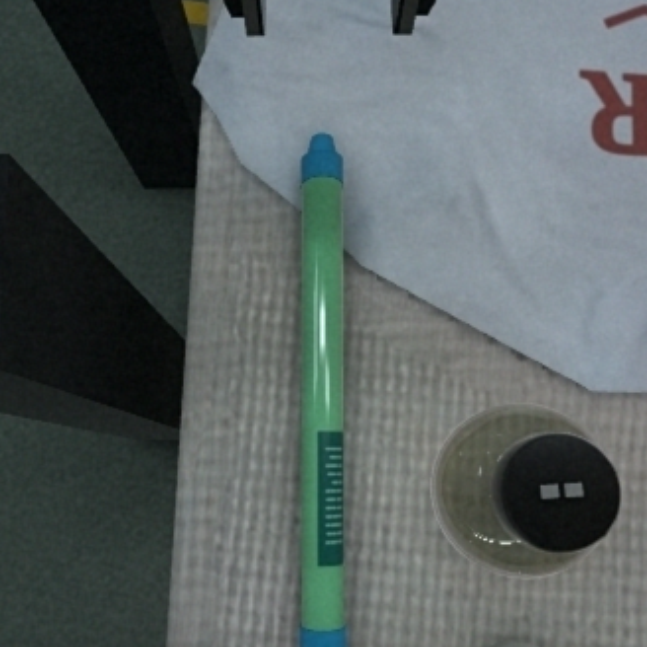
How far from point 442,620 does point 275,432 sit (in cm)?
14.9

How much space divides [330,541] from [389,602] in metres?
0.058

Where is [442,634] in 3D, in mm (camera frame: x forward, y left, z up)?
(299, -70, -183)

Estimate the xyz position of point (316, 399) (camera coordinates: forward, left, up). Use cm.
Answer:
(30.8, 0.4, -4.5)

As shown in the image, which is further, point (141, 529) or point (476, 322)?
point (141, 529)

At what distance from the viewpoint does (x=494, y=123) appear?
14.93 inches

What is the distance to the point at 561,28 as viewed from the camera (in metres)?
0.396

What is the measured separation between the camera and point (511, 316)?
0.346 metres

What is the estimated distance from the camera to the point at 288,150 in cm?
37.3

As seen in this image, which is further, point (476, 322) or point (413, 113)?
point (413, 113)

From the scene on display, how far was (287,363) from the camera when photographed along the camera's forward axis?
1.119 ft

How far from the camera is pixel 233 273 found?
0.356m

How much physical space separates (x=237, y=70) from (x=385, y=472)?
0.271m

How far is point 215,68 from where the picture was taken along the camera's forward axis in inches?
15.28

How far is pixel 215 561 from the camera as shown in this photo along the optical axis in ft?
1.006

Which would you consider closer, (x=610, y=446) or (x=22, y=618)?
(x=610, y=446)

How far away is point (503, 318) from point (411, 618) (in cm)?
18.7
